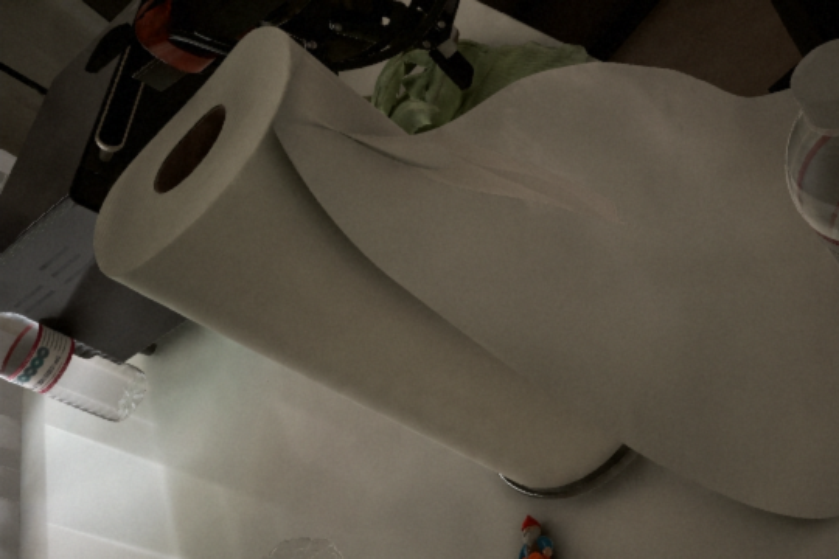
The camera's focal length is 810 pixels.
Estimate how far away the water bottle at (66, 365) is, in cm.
81.0
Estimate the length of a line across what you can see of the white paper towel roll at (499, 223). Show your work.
Physical size ≈ 19.9 cm
Opposite edges: (473, 460), (516, 81)
Size in the image = √((516 - 473)² + (460 - 81)²) = 381 px
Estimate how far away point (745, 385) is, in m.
0.395
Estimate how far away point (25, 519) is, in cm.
93.4
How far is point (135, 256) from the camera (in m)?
0.315
